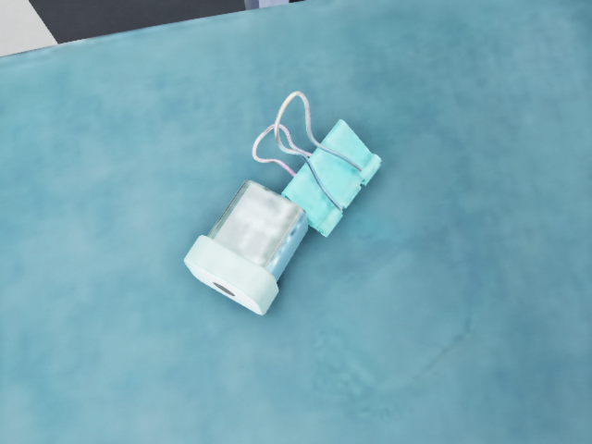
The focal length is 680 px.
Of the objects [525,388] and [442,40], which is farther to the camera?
[442,40]

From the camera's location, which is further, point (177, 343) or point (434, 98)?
point (434, 98)

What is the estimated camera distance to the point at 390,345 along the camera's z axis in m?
0.209

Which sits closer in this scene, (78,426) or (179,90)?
(78,426)

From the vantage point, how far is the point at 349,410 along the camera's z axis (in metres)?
0.203

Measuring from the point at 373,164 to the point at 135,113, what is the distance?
0.284 ft

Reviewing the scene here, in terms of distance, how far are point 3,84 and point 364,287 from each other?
0.151 metres

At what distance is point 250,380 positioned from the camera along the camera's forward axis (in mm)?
208

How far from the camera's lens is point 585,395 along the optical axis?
0.656 feet

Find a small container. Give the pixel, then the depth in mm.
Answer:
[257,235], 202 mm

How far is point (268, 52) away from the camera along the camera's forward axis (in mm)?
247

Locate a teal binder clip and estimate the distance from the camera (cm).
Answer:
(333, 185), 21.9 cm

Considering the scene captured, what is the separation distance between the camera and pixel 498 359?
0.205 meters

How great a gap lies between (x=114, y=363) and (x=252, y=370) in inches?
1.72

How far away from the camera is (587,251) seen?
0.703ft

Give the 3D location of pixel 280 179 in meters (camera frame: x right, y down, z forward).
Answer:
(-0.005, -0.014, 0.230)

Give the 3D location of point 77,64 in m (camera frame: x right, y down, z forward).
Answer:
(-0.080, -0.058, 0.251)

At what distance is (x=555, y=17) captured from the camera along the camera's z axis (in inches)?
9.58

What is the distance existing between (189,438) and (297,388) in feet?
0.117
